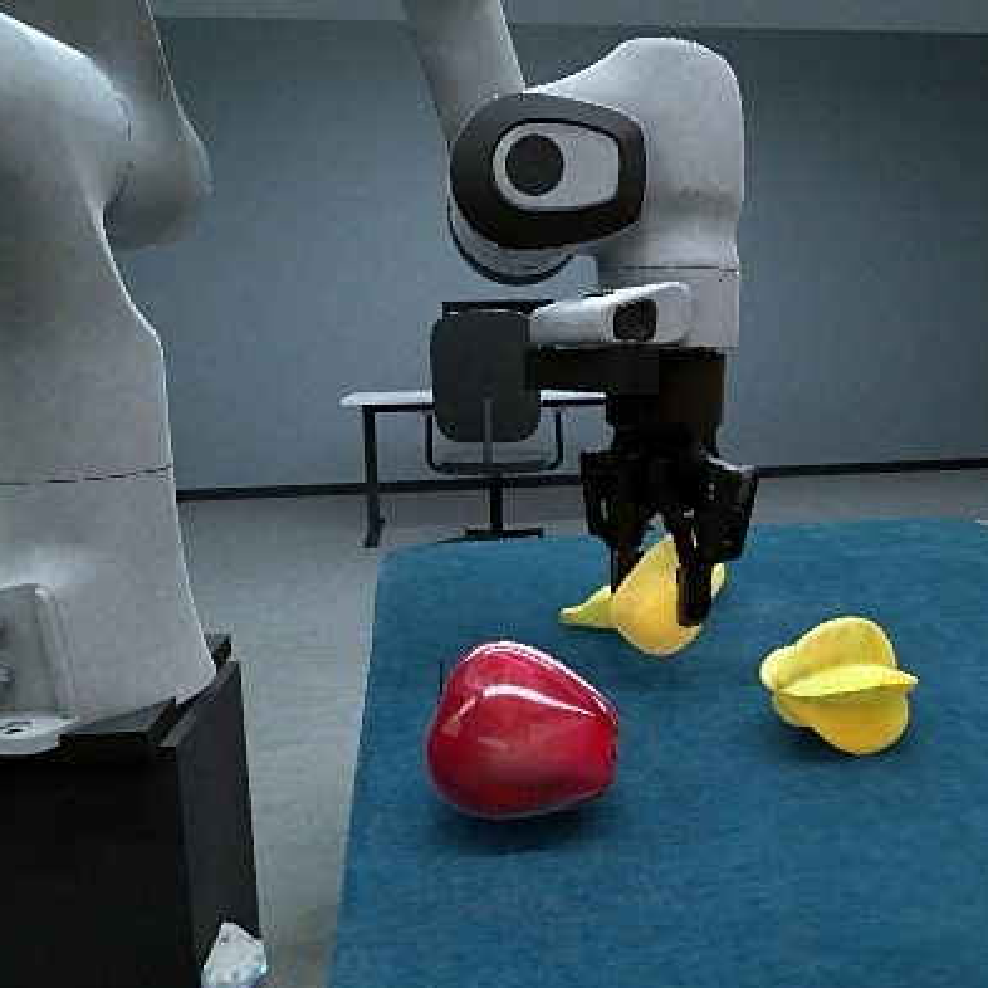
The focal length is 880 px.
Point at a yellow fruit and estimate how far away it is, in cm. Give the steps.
Position in the image: (657, 587)
Endpoints: (637, 563), (665, 653)
Apparent span = sqrt((665 - 637)**2 + (653 - 563)**2) = 94 px
Real span ~ 5.9 cm
Distance from the camera = focal length * real span / apparent span = 880 * 5.9 / 94 = 55.2 cm
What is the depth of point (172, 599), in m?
0.541
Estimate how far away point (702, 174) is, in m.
0.500
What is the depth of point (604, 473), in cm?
60.2
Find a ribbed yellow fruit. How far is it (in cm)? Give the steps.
Position in the image: (850, 675)
Endpoints: (804, 636), (884, 748)
Apparent span = sqrt((884 - 804)**2 + (748 - 636)**2) = 138 px
Real span ~ 7.5 cm
Distance from the camera = focal length * real span / apparent span = 880 * 7.5 / 138 = 47.8 cm
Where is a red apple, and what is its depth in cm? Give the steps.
Position in the image: (511, 700)
Endpoints: (432, 721), (615, 744)
Apparent span = sqrt((615 - 432)**2 + (744 - 721)**2) = 184 px
Real span ~ 8.1 cm
Distance from the camera = focal length * real span / apparent span = 880 * 8.1 / 184 = 38.7 cm
